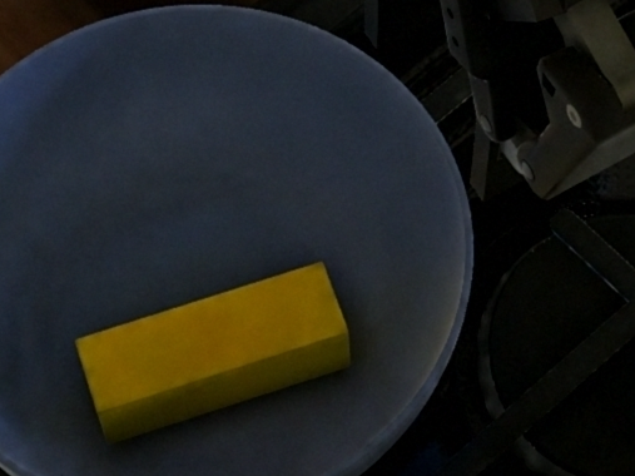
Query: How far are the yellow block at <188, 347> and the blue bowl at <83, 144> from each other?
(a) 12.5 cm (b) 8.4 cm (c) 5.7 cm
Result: b
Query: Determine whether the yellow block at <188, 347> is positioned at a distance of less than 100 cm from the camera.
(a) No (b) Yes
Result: b
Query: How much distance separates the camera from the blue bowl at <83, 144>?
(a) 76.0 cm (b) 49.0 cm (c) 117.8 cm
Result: a
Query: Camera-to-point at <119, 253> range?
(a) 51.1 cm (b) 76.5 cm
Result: b
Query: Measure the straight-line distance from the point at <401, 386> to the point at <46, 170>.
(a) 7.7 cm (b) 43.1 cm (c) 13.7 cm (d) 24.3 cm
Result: c
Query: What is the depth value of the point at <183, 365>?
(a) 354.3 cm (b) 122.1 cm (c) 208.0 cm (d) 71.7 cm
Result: d
